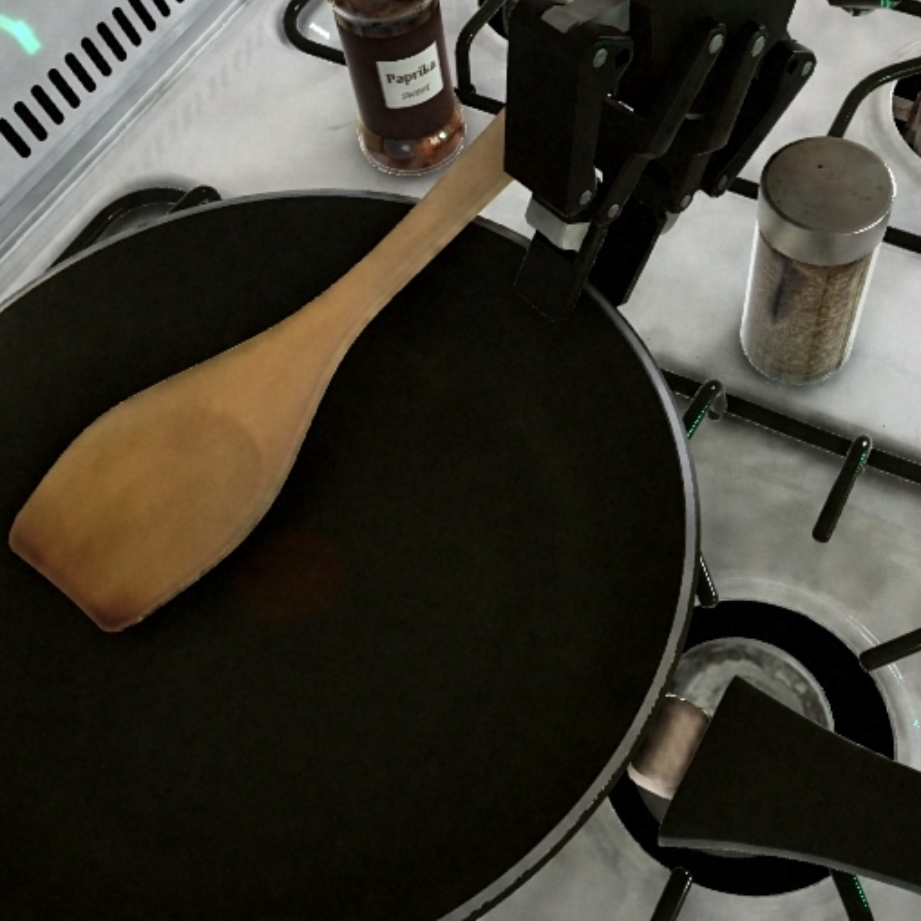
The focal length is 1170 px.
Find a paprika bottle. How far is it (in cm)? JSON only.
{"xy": [379, 47], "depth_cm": 46.4}
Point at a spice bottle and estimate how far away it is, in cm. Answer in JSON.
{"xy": [804, 319], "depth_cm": 41.8}
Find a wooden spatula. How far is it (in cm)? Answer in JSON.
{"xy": [147, 509], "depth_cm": 38.9}
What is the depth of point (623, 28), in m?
0.318
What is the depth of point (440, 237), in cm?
40.2
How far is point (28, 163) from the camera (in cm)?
50.5
